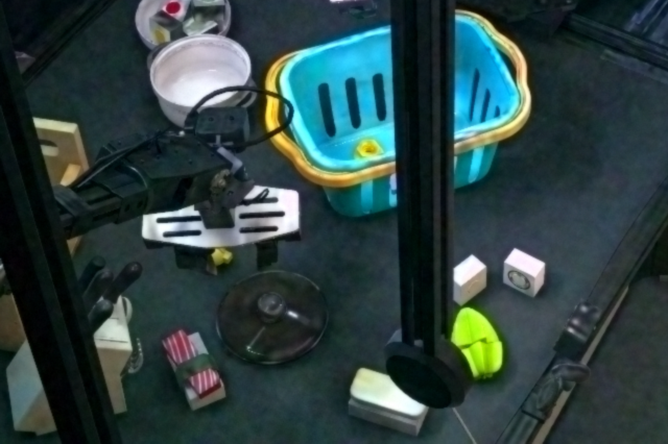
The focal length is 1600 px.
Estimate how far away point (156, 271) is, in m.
1.720
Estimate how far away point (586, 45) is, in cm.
194.6
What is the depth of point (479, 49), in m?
1.782
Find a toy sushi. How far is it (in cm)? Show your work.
Pixel: (190, 367)
Opposite edges: (177, 379), (215, 362)
Apparent size = sqrt((215 - 177)^2 + (379 - 362)^2) = 42 px
True size ≈ 4.1 cm
Depth = focal length * true size / apparent size = 1600 * 4.1 / 42 = 156.2 cm
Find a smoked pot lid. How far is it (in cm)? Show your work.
Pixel: (272, 306)
Opposite edges: (216, 317), (329, 317)
Apparent size = 329 - 216 = 113 px
True size ≈ 11.8 cm
Depth = focal length * true size / apparent size = 1600 * 11.8 / 113 = 167.1 cm
